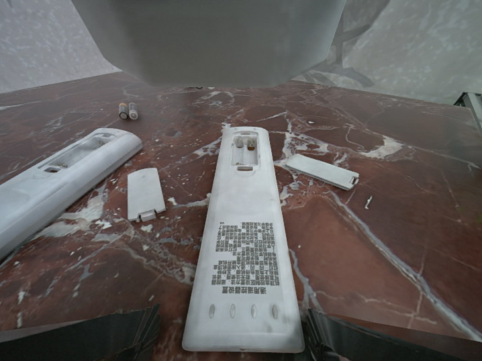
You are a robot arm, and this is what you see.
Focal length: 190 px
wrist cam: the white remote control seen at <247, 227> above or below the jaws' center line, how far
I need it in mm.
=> Up by 43 mm
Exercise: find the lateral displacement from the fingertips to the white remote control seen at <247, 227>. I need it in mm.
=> Right by 7 mm
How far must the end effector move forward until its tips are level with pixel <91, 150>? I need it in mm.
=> Around 90 mm
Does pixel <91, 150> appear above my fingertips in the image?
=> Yes
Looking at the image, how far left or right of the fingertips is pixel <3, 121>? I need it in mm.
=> Left by 330 mm
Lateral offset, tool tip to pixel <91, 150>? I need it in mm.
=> Left by 142 mm
